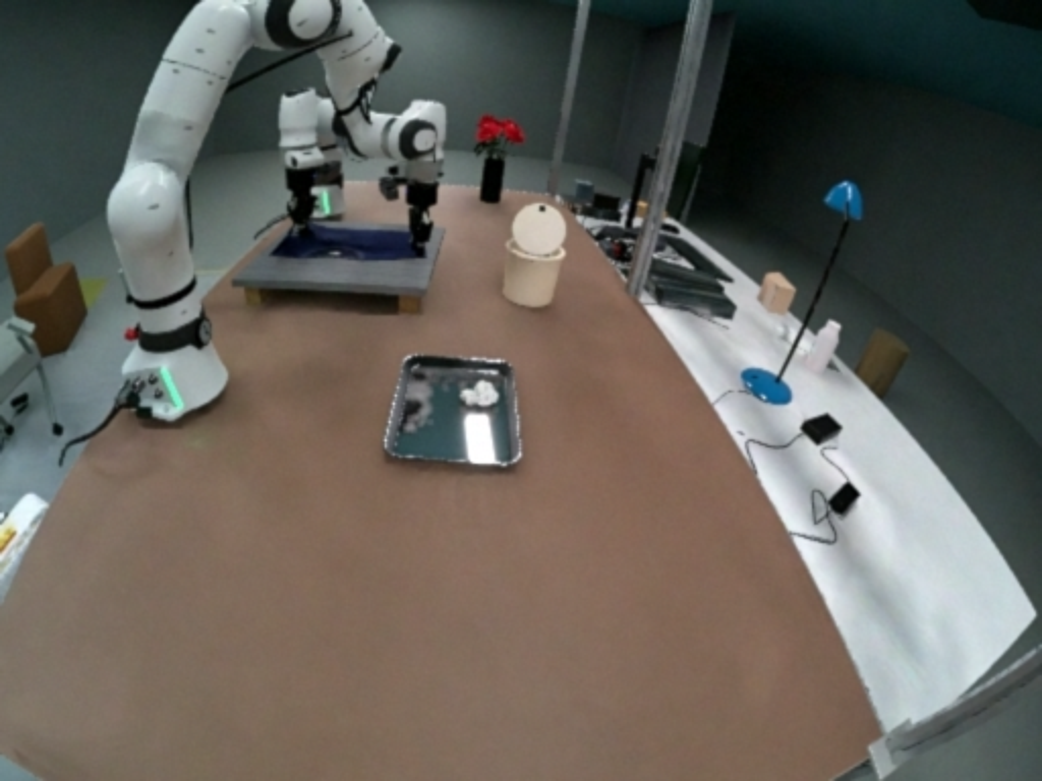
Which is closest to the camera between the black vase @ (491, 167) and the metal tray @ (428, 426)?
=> the metal tray
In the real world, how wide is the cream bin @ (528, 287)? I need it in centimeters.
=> 13.0 cm
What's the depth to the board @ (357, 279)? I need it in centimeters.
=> 92.4 cm
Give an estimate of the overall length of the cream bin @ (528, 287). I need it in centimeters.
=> 24.6 cm
